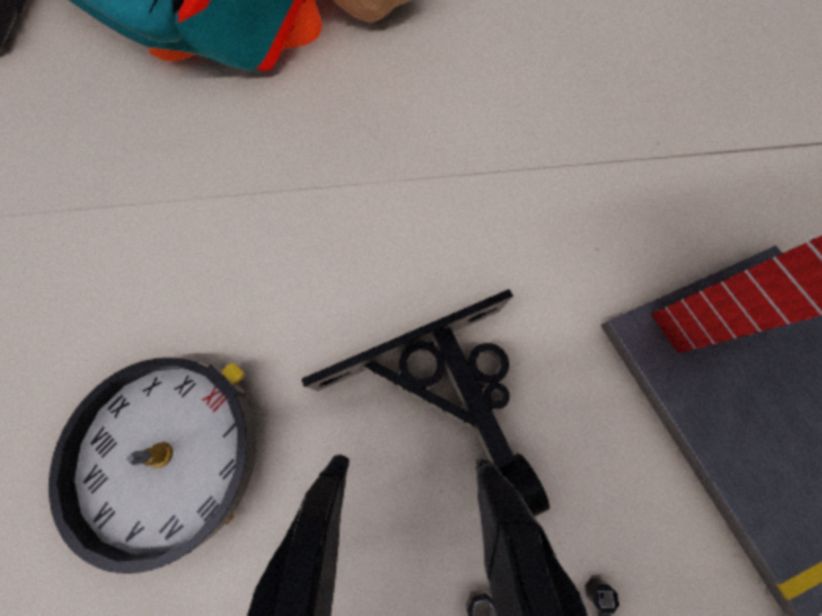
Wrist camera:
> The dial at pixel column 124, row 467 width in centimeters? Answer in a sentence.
It measures about 9.9 centimeters.
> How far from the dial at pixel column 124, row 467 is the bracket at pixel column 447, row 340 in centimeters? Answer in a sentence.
The distance is about 17.5 centimeters.
